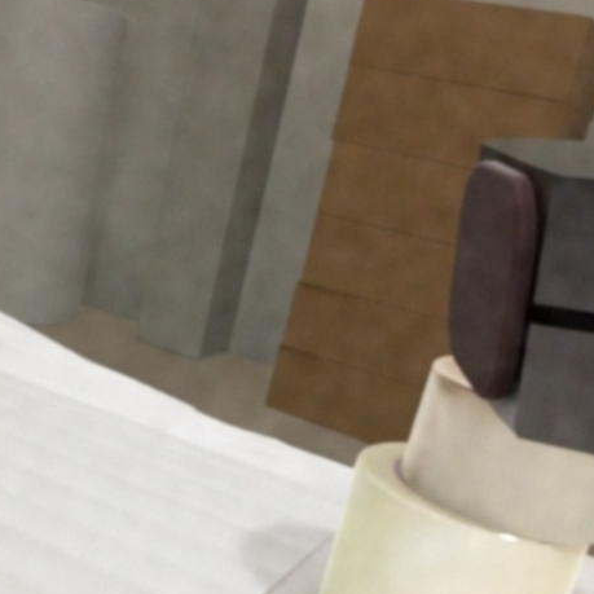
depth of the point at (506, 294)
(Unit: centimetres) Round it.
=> 12 cm
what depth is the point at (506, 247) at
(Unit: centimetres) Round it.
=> 12 cm
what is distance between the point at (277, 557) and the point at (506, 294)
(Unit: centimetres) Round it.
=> 36 cm
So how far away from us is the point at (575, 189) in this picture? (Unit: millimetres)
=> 115 mm
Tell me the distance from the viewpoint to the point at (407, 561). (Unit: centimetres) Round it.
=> 38 cm
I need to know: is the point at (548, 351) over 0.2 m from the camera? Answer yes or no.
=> no
